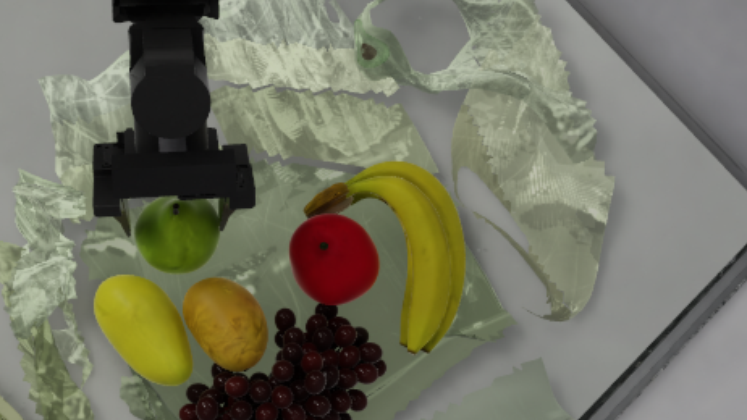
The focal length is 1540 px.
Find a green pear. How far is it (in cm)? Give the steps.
Position in the image: (173, 226)
Edge pixels: (134, 235), (219, 235)
Apparent span = 219 - 134 = 85 px
Real span ≈ 7.1 cm
Distance = focal length × real span / apparent span = 1540 × 7.1 / 85 = 128.6 cm
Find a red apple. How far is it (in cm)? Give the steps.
Position in the image: (330, 251)
Edge pixels: (312, 216), (353, 300)
Apparent span = √((353 - 312)² + (300 - 216)²) = 93 px
Real span ≈ 8.2 cm
Distance = focal length × real span / apparent span = 1540 × 8.2 / 93 = 135.8 cm
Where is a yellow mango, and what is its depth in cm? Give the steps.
Position in the image: (162, 352)
Edge pixels: (111, 277), (182, 384)
Apparent span = √((182 - 111)² + (384 - 277)²) = 128 px
Real span ≈ 10.8 cm
Distance = focal length × real span / apparent span = 1540 × 10.8 / 128 = 129.9 cm
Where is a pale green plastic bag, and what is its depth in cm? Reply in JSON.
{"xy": [290, 123], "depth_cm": 140.4}
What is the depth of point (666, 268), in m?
1.481
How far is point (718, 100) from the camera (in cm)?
148.4
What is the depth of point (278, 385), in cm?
132.1
